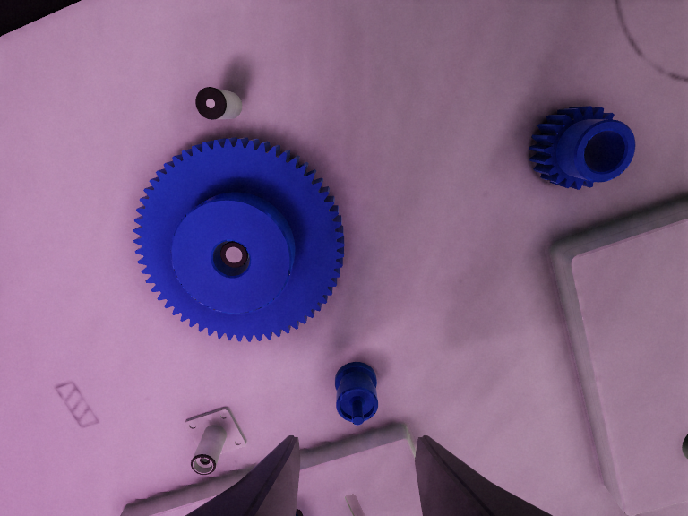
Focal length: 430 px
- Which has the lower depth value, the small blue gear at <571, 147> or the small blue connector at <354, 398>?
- The small blue gear
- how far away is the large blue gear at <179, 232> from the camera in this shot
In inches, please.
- About 4.6 inches
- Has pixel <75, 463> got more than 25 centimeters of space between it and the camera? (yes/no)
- No
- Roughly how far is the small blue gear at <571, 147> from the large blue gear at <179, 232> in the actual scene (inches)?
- About 4.1 inches
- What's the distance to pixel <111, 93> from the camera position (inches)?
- About 4.9 inches
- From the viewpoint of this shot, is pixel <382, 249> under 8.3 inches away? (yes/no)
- Yes
